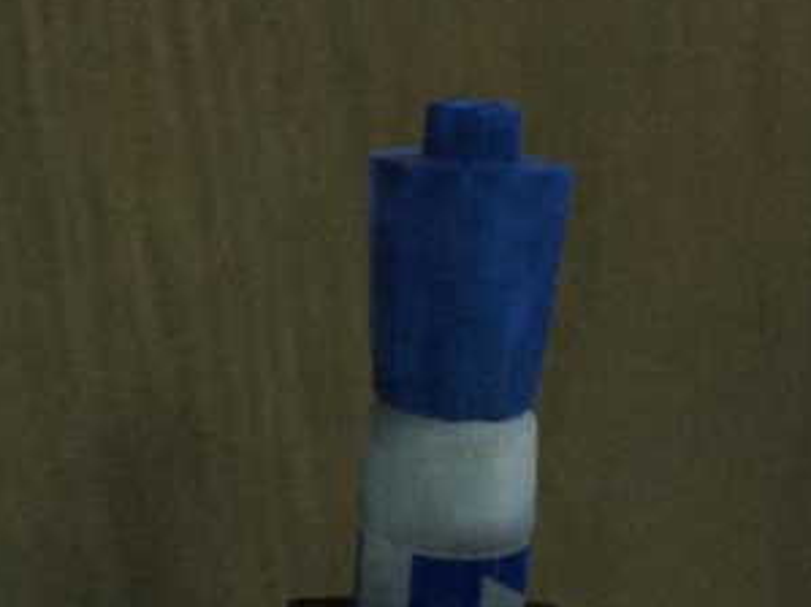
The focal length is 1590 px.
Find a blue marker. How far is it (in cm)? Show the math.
Position in the image: (416, 586)
Edges: (355, 543), (528, 558)
Size in the image = √((528 - 355)² + (558 - 543)²) = 174 px
Actual size ≈ 1.6 cm
Distance = focal length × actual size / size in the image = 1590 × 1.6 / 174 = 14.6 cm
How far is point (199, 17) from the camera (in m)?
0.240
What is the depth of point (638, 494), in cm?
25.3
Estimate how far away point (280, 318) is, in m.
0.248
